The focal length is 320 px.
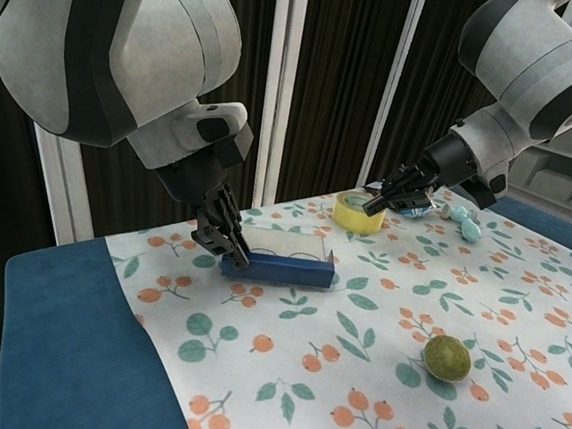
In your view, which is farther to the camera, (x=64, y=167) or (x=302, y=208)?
(x=302, y=208)

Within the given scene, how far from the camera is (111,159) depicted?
57.0 centimetres

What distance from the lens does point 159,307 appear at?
410 millimetres

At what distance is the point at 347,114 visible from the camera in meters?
1.042

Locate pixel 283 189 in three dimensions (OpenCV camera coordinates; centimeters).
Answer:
(-0.6, -7.8, 103.2)

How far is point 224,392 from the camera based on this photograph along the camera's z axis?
0.327 metres

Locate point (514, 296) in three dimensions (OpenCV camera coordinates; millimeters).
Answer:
(386, 139, 539)

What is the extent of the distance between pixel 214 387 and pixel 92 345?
14.5cm

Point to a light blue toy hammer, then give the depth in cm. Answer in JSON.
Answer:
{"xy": [472, 234], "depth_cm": 66.9}

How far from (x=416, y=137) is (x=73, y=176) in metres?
1.111

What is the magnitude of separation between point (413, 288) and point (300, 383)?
26.5cm

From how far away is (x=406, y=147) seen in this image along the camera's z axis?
4.035 ft

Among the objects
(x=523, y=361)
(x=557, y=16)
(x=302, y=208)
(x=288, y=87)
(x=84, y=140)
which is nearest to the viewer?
(x=84, y=140)

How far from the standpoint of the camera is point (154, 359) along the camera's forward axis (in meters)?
0.349

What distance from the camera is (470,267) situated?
59.6cm

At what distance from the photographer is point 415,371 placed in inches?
15.09

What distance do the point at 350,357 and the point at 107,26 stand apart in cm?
38.7
